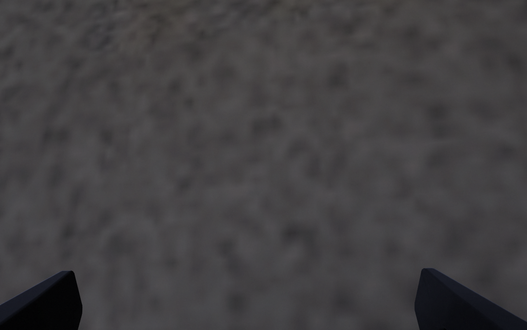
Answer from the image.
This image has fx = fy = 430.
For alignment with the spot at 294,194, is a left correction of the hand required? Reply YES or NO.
NO.

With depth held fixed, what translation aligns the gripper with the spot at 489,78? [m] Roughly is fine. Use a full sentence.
To line the gripper up with the spot at 489,78, it should move 0.13 meters right and 0.01 meters up.

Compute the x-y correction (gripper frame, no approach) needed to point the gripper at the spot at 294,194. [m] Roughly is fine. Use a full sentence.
Aligning the claw with the spot at 294,194 in the gripper's frame takes 0.02 meters right and 0.04 meters down.

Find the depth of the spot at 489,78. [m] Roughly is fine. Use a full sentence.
The depth of the spot at 489,78 is 0.24 meters.

